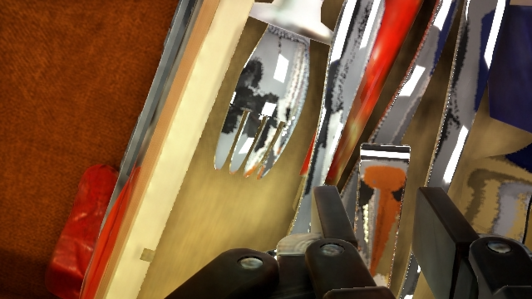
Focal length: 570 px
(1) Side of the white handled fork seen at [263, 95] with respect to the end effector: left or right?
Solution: left
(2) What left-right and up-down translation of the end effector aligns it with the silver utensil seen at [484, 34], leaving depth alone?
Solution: right 3.7 cm; up 5.2 cm
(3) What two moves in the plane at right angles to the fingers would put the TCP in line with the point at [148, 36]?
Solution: left 9.2 cm; up 3.8 cm
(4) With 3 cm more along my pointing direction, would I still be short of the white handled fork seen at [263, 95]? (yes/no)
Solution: no
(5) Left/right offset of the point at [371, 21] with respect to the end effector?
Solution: right 0.1 cm
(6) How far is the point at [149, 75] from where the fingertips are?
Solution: 16.7 cm
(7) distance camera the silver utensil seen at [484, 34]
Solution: 17.8 cm
